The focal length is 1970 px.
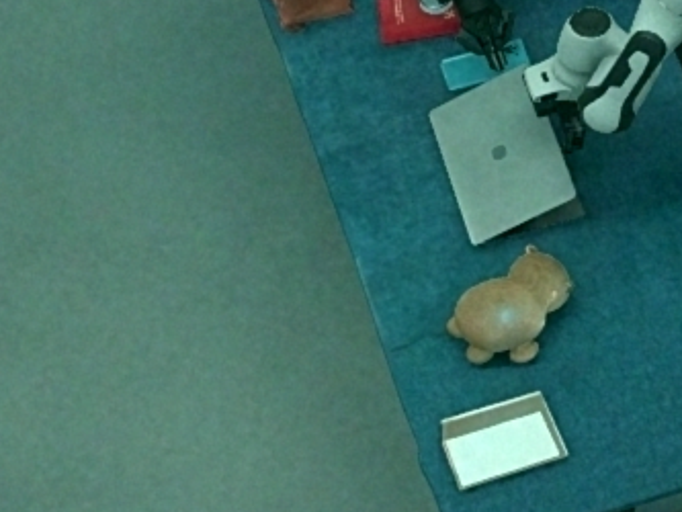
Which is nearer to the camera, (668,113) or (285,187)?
(668,113)

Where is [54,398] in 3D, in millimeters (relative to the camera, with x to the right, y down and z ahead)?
(-640, 317, 4362)

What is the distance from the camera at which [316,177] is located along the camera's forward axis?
457.4 centimetres

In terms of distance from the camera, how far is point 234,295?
4445 millimetres

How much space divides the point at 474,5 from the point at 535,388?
28.88 inches

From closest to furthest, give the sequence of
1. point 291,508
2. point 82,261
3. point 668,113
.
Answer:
1. point 668,113
2. point 291,508
3. point 82,261

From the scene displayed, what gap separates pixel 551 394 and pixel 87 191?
5.051 feet

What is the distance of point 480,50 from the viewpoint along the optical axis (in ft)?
12.241

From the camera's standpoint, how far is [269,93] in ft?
15.403

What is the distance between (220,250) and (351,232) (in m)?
0.884

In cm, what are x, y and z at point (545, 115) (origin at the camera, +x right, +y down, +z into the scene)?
(36.2, -24.8, 350.3)

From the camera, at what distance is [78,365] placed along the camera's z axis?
4395 millimetres

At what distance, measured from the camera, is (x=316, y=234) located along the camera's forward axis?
4502 mm

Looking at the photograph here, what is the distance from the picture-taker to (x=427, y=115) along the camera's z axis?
3.777m

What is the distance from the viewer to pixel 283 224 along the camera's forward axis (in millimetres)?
4522

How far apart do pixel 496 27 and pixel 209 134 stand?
1.116 meters

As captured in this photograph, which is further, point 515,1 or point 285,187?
point 285,187
